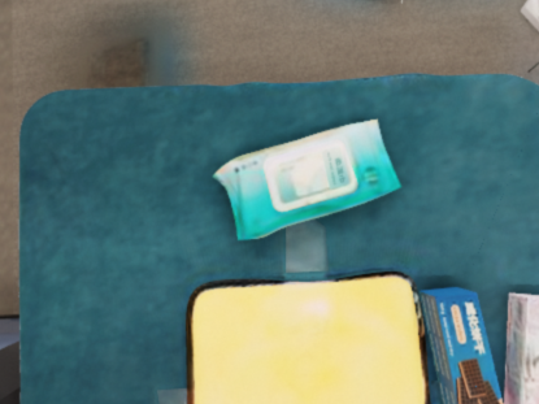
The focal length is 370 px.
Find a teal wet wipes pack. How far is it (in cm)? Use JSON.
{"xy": [320, 177], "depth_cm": 43.7}
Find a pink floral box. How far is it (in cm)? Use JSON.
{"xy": [537, 399], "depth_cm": 43.8}
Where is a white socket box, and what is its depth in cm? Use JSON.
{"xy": [535, 14], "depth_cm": 123.4}
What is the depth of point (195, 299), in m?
0.47
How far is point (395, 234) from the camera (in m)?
0.48
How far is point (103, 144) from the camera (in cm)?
48.8
